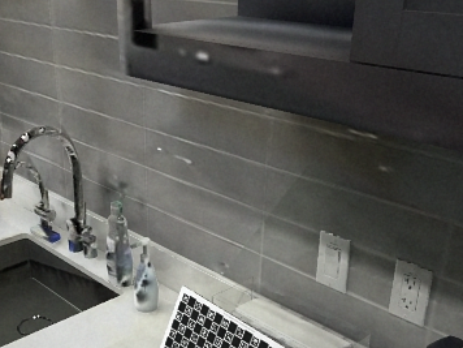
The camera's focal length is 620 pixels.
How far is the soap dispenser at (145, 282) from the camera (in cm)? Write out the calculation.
True size ≈ 19.6 cm
Edges: (142, 237), (147, 312)
Apparent size = √((147 − 142)² + (312 − 237)²) = 75 px
Depth = focal length × true size / apparent size = 620 × 19.6 / 75 = 162.0 cm
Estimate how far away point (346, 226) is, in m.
1.198
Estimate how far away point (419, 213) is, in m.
1.074
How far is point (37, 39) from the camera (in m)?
1.819
